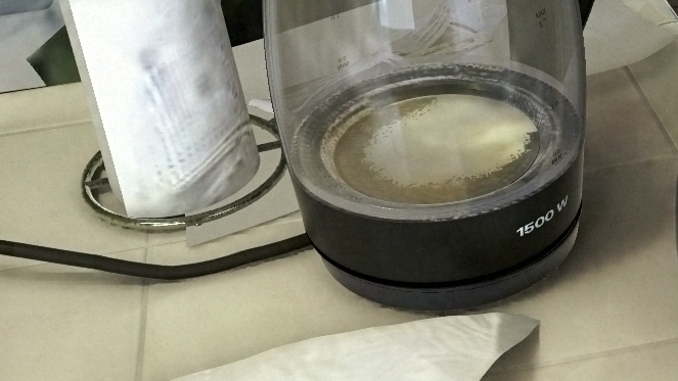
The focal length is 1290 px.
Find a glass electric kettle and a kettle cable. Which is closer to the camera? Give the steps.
Glass electric kettle: at (418, 120), depth ≈ 58.1 cm
Kettle cable: at (239, 259), depth ≈ 69.3 cm
Depths: 58.1 < 69.3
Closer to the camera: glass electric kettle
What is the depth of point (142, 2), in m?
0.677
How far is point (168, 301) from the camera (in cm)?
67.6
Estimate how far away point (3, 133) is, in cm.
84.8
